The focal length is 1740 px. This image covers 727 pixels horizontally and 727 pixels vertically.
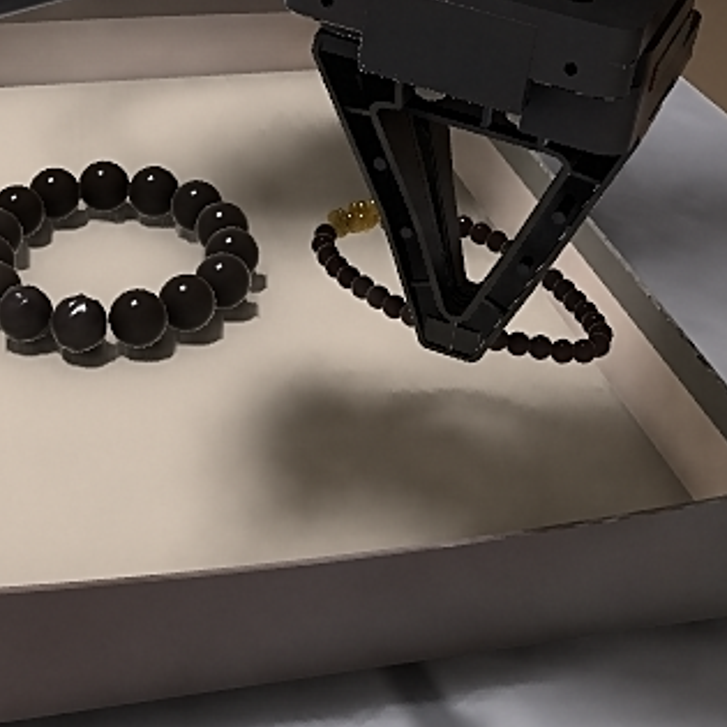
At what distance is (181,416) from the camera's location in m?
0.437

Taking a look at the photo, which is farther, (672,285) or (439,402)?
(672,285)

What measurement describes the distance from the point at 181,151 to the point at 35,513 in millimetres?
190

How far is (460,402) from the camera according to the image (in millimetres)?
452

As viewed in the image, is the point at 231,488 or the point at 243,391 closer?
the point at 231,488

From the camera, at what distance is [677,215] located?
582 millimetres

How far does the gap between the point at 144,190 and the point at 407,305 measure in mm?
147

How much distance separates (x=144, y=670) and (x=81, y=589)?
27mm

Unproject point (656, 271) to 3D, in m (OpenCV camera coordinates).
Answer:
(0.091, -0.029, 0.544)

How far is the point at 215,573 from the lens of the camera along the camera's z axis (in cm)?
34.0

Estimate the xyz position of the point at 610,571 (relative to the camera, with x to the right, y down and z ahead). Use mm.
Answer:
(52, 43, 372)

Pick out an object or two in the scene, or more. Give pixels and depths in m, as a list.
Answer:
- large black bead bracelet (199, 208): 0.506 m
- dark red bead bracelet (573, 303): 0.403 m

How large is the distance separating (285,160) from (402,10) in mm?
262

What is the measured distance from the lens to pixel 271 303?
19.12 inches

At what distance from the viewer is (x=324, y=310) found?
485mm

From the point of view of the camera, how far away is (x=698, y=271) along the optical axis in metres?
0.550

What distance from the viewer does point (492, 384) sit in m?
0.460
